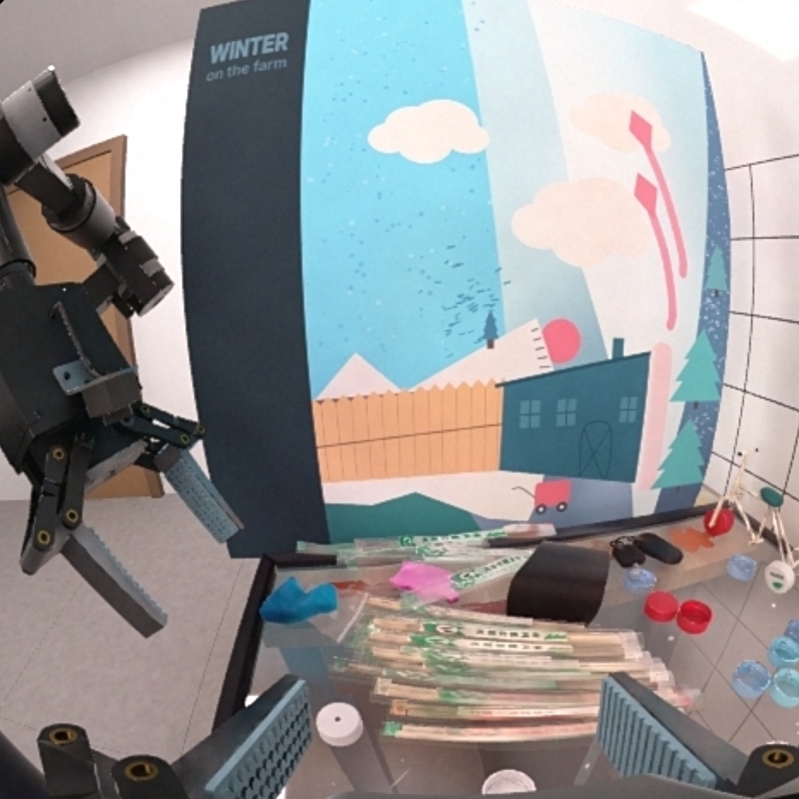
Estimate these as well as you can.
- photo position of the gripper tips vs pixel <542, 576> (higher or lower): lower
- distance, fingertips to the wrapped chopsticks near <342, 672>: 20 cm
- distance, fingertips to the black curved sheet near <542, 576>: 22 cm
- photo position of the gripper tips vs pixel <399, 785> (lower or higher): higher
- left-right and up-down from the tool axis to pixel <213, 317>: 21 cm left and 23 cm up
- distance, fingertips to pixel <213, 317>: 37 cm
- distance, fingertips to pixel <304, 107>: 44 cm
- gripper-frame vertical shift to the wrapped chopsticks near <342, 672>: 6 cm down
